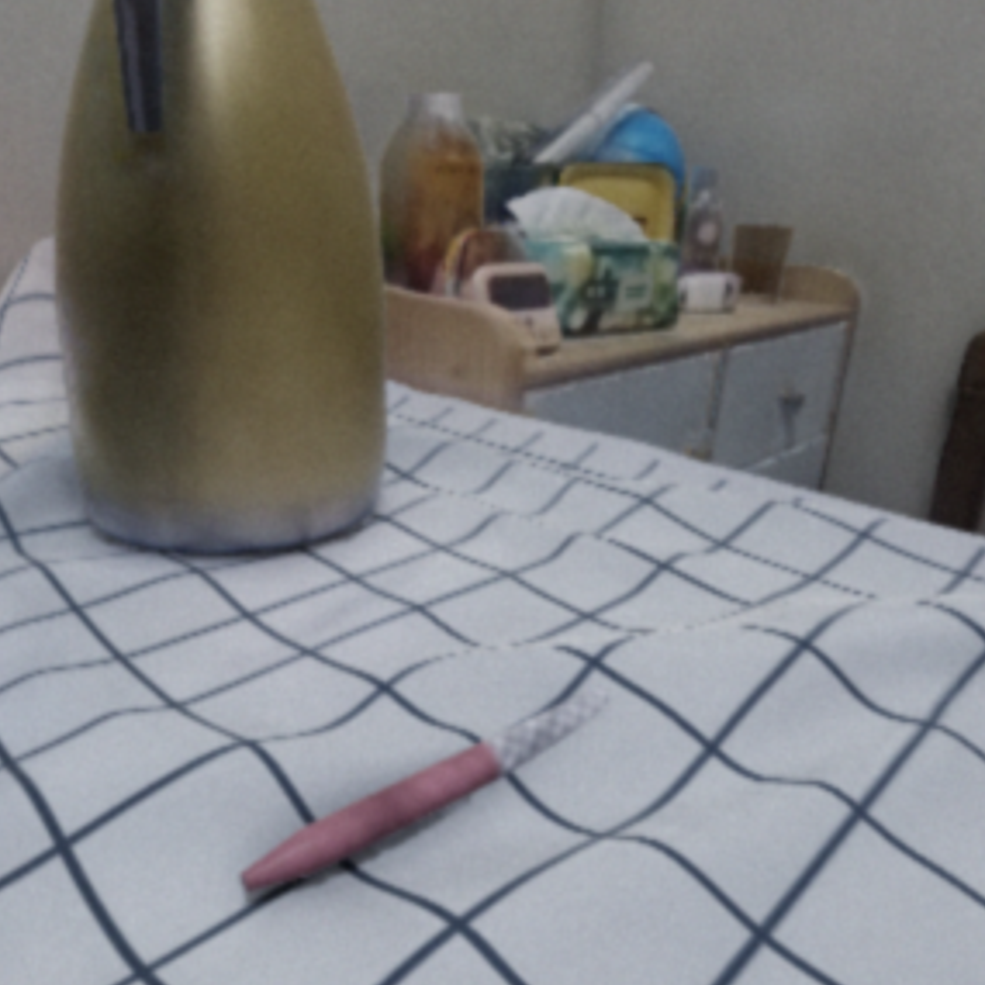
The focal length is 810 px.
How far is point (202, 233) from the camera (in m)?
0.279
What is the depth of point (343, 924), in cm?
15.6
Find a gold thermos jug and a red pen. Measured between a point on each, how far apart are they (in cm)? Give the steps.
Gold thermos jug: at (264, 419), depth ≈ 30.3 cm
Red pen: at (298, 855), depth ≈ 16.8 cm
Offset in the image plane ≈ 10.7 cm
Depth offset = 30.3 - 16.8 = 13.5 cm
Straight-line distance = sqrt(offset in the image plane^2 + depth offset^2) = sqrt(10.7^2 + 13.5^2) = 17.2 cm
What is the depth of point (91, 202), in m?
0.287
